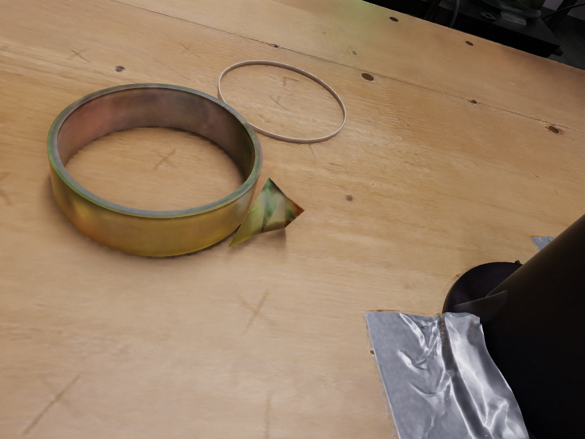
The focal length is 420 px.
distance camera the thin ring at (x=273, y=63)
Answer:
around 277 mm
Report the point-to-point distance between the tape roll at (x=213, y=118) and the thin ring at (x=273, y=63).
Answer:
around 97 mm
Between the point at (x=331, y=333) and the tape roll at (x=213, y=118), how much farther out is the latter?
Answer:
around 41 mm
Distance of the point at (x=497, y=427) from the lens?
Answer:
around 148 mm
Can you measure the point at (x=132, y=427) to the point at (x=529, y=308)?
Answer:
around 135 mm
